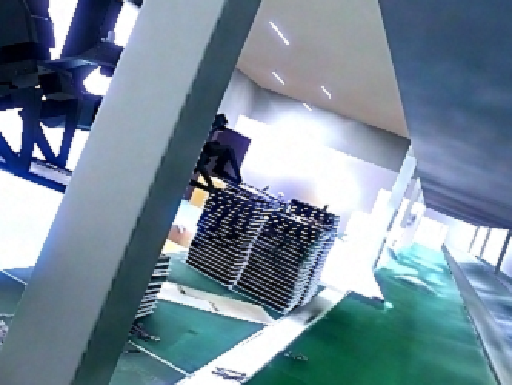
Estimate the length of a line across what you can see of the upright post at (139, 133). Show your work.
Real size ~ 6.6 cm
Edge pixels: (96, 115), (199, 158)
Size in pixels = sqrt((199 - 96)**2 + (158 - 115)**2) = 112 px
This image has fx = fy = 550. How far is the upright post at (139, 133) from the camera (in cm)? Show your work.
Distance from the camera = focal length * real size / size in pixels = 550 * 6.6 / 112 = 32.4 cm
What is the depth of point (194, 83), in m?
0.304
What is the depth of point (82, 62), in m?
0.564
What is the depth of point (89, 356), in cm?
30.0
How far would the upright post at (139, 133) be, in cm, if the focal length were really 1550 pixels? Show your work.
Distance from the camera = focal length * real size / size in pixels = 1550 * 6.6 / 112 = 91.3 cm
